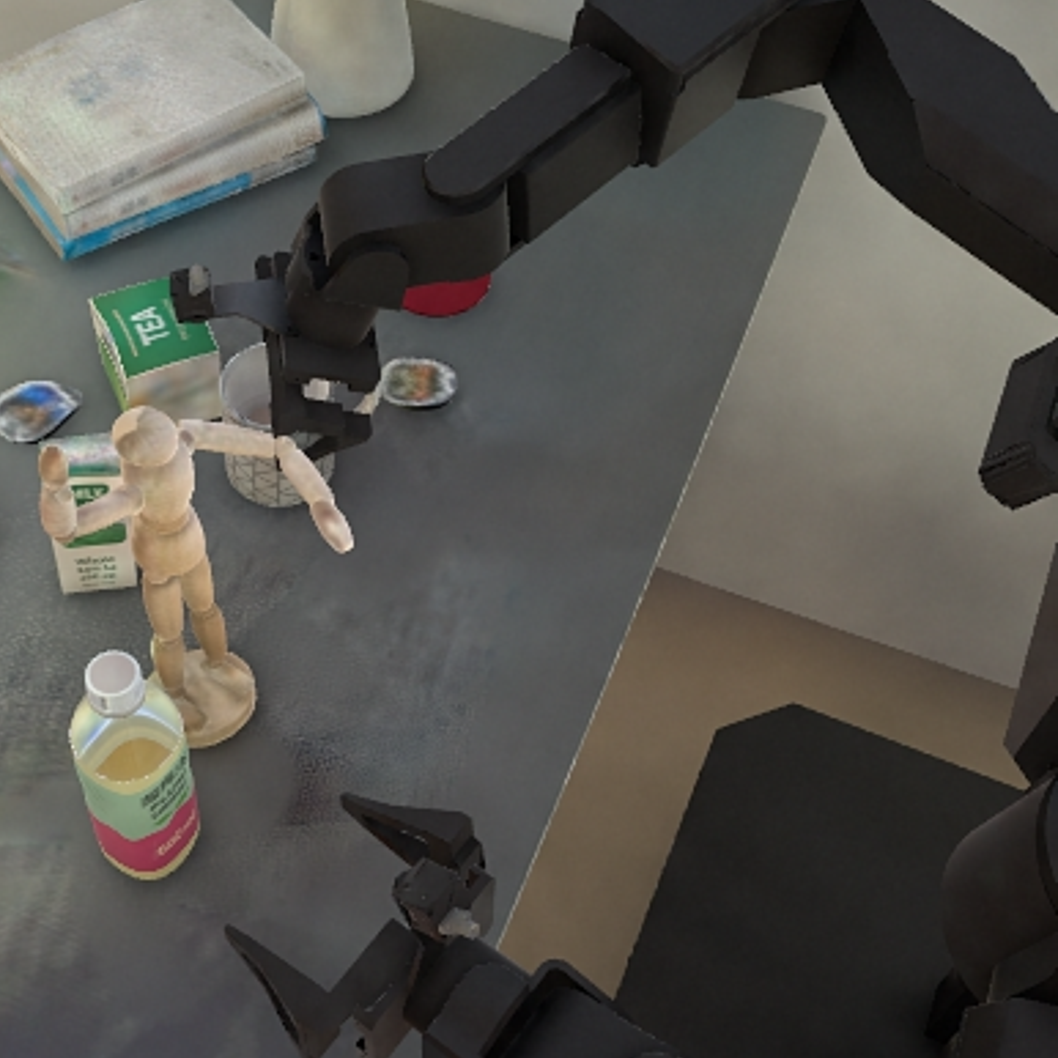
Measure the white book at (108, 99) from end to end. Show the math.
Real size ≈ 23.1 cm
Opposite edges: (8, 149), (256, 27)
Apparent size = √((256 - 8)² + (149 - 27)²) = 276 px
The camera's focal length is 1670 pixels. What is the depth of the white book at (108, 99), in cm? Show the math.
Depth = focal length · real size / apparent size = 1670 · 23.1 / 276 = 139.8 cm
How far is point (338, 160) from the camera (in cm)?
139.5
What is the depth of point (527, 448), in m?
1.224
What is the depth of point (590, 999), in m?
0.819
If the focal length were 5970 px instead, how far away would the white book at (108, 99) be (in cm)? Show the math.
Depth = focal length · real size / apparent size = 5970 · 23.1 / 276 = 499.7 cm
